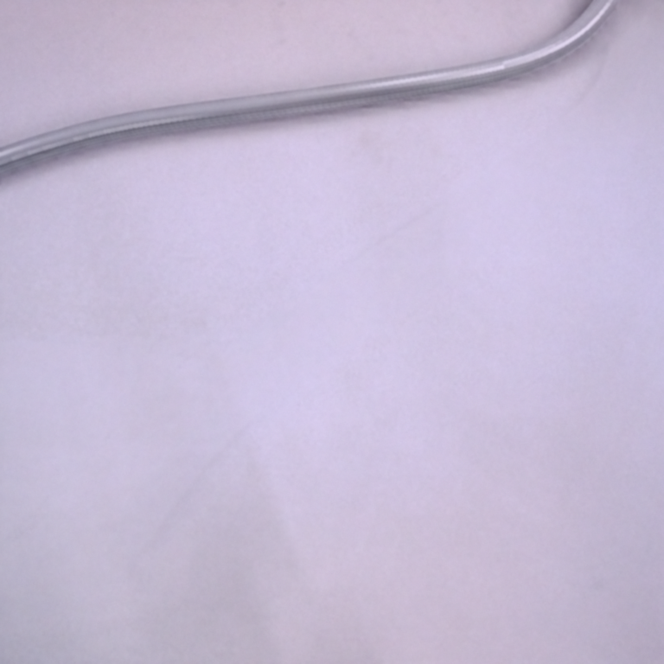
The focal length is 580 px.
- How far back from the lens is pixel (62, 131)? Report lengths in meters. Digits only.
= 0.177
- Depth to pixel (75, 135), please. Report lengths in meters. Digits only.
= 0.177
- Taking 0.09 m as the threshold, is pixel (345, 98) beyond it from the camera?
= yep
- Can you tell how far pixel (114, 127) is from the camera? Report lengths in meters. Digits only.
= 0.179
